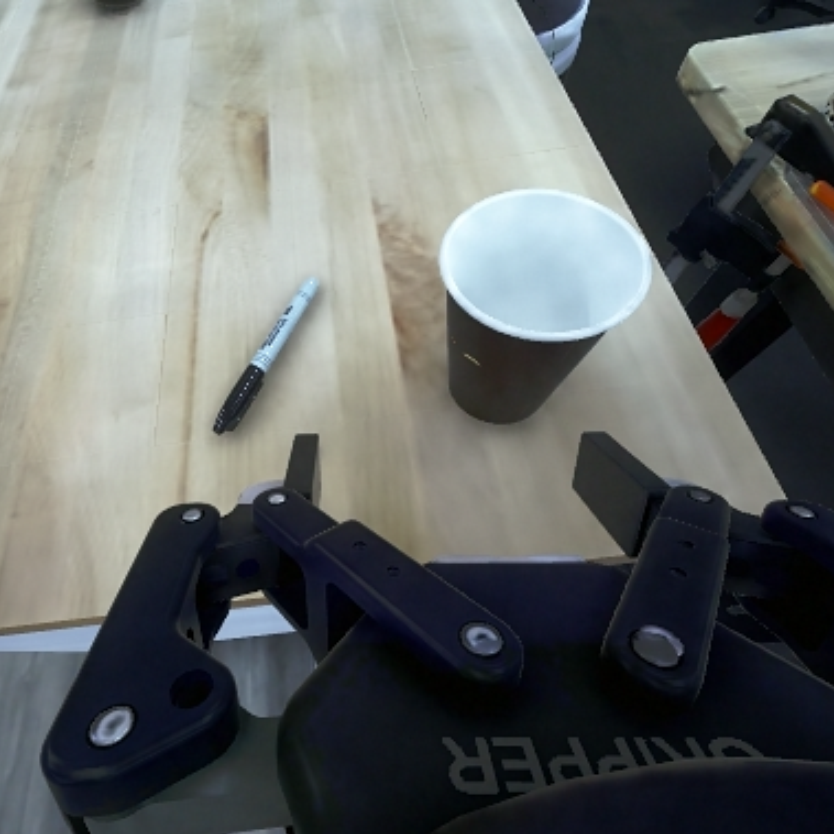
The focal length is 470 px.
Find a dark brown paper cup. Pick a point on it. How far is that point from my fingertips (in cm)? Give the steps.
Where the fingertips would meet: pixel (442, 441), depth ≈ 16.6 cm
Dark brown paper cup: pixel (560, 271), depth ≈ 24.9 cm
Ahead = object depth - fingertip depth = 24.9 - 16.6 = 8.3 cm
Right of the fingertips ≈ 7.9 cm
Down from the fingertips ≈ -8.7 cm
Straight-line distance = sqrt(ahead^2 + right^2 + down^2) = sqrt(8.3^2 + 7.9^2 + (-8.7)^2) = 14.4 cm
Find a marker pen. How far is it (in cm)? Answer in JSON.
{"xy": [265, 350], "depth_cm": 31.3}
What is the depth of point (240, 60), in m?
0.50
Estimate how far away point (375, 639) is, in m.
0.07
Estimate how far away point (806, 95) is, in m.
0.40
